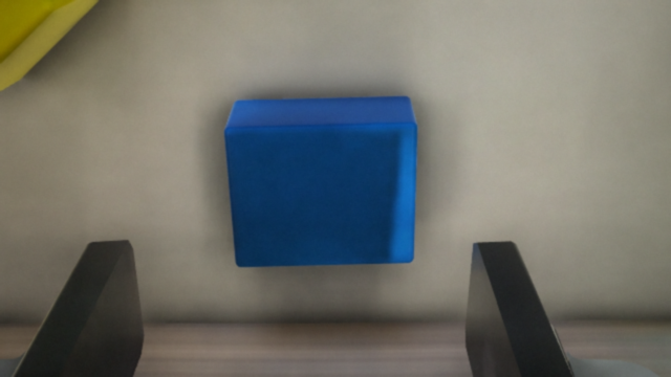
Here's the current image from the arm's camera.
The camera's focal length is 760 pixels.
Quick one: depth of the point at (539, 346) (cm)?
9.8 centimeters
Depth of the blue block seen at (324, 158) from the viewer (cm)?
13.9 centimeters
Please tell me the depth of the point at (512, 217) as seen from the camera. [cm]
16.2 centimeters
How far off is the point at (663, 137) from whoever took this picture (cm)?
15.5 centimeters
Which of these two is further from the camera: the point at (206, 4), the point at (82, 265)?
the point at (206, 4)
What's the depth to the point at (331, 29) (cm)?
14.4 centimeters
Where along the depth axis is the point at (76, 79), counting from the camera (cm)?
14.8 centimeters
